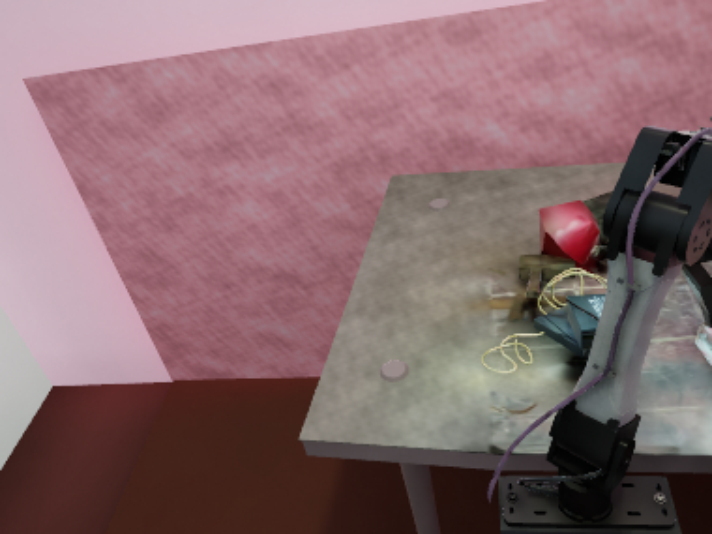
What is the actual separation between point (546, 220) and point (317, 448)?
55.0 centimetres

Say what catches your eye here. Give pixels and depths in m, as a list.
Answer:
- red curved sheet (581,242): 1.206 m
- battery (559,323): 1.134 m

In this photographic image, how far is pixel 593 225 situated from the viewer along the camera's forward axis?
47.39 inches

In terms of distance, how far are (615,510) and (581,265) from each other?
49.3 cm

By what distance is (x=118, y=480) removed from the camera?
2.066 meters

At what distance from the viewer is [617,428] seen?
0.770 meters

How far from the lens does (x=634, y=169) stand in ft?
2.378

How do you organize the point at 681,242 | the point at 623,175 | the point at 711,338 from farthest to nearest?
the point at 711,338 > the point at 623,175 > the point at 681,242

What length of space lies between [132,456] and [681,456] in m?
1.693

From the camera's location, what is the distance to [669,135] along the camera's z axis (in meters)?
0.725

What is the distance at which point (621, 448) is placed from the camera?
0.781 m

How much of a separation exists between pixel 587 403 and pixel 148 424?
176.3 centimetres

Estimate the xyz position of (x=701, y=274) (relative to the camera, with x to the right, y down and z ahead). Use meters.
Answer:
(0.473, 0.011, 0.952)

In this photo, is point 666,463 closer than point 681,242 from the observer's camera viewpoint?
No

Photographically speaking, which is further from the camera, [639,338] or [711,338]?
[711,338]

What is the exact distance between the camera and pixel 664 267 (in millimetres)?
701

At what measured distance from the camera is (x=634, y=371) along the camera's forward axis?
2.521ft

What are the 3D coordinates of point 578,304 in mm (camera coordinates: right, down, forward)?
(343, 58, 1072)
